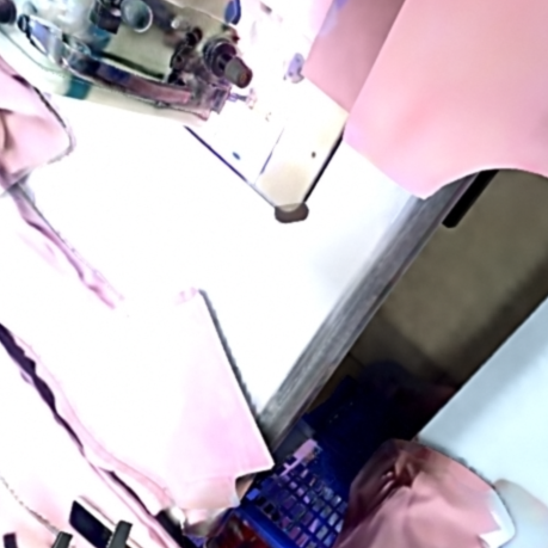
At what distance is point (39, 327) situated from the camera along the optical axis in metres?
0.752

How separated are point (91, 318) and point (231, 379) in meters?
0.226

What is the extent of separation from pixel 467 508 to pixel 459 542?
64mm

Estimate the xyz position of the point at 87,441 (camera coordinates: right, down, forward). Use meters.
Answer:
(-0.254, 0.256, 0.726)

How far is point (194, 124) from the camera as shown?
0.431 m

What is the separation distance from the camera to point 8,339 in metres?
0.769

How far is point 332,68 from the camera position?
456 millimetres

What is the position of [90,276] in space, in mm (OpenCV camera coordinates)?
(-218, 20, 687)

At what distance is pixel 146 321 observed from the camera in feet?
2.083

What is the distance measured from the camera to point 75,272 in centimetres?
69.4

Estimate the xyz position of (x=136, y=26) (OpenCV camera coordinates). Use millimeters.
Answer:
(-63, -122, 305)

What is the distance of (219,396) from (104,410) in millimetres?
215

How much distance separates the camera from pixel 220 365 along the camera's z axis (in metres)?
0.577

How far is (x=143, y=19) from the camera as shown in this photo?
0.304 m

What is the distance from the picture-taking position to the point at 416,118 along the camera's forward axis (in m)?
0.274
